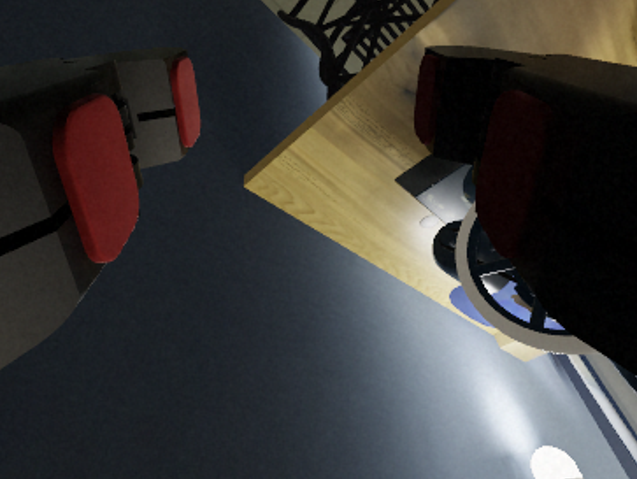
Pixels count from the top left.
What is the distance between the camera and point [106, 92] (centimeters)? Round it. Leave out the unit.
8
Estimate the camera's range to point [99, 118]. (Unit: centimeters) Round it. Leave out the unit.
7
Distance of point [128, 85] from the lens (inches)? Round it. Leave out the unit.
4
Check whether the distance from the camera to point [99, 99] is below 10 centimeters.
yes
